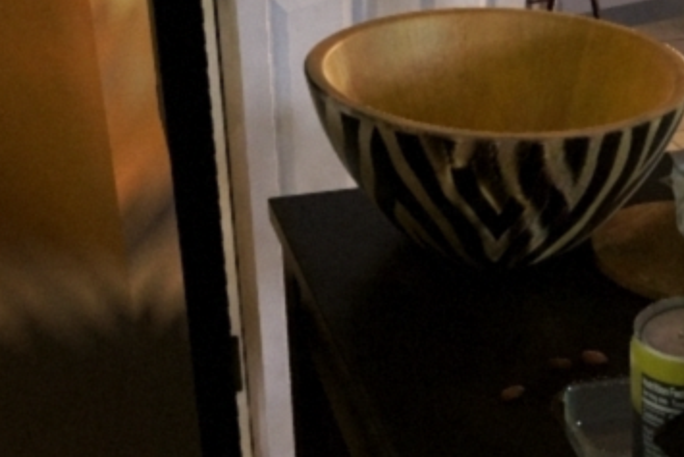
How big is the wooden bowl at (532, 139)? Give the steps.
Actual span ≈ 26.0 cm
Edges: (328, 138), (671, 138)
Span in the image = 671 − 328 = 343 px
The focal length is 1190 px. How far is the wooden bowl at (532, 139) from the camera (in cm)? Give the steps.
Depth = focal length × actual span / span in the image = 1190 × 26.0 / 343 = 90.2 cm
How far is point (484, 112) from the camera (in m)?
1.089
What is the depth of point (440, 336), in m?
0.892
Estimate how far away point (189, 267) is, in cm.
155.5
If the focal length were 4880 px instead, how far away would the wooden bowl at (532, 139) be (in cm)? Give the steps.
Depth = focal length × actual span / span in the image = 4880 × 26.0 / 343 = 369.9 cm
